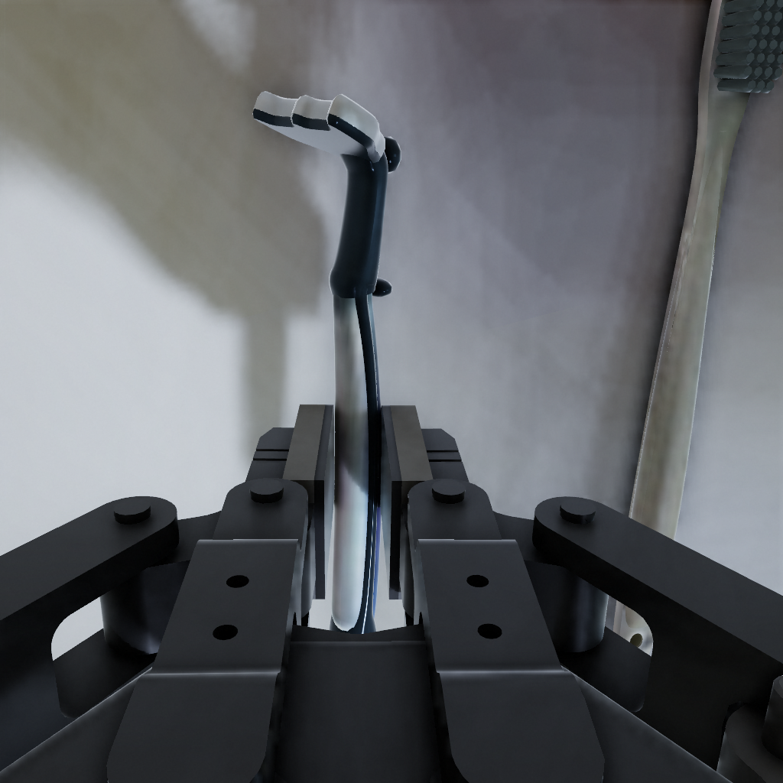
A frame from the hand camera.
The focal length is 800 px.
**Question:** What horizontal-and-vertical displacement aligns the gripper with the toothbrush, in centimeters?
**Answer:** Right: 8 cm / up: 8 cm

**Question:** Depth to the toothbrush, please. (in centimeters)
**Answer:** 16 cm

